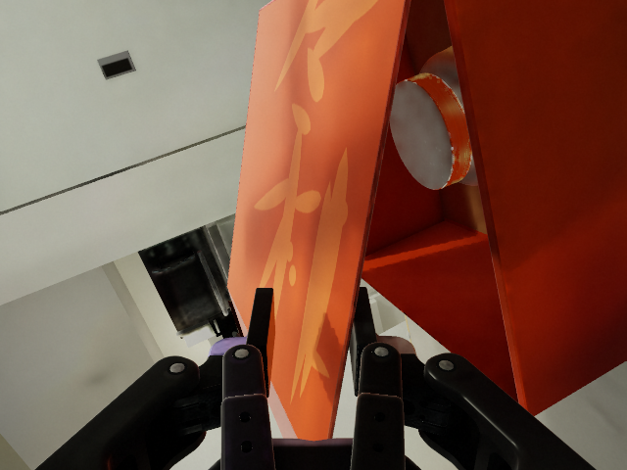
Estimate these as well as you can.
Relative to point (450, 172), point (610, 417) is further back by 6 cm.
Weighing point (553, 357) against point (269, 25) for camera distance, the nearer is point (553, 357).
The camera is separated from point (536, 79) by 17 cm.
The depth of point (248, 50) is 175 cm.
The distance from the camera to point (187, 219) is 191 cm.
